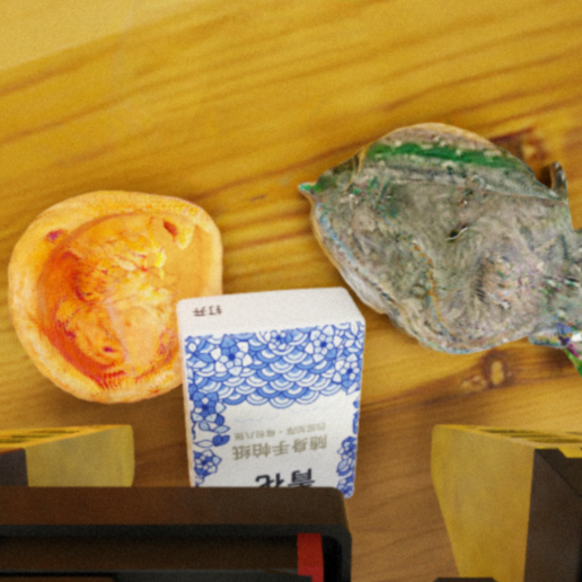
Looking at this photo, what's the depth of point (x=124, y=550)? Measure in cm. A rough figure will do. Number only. 7
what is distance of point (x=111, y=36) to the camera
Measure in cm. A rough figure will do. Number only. 13
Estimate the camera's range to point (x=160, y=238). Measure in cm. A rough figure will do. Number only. 15
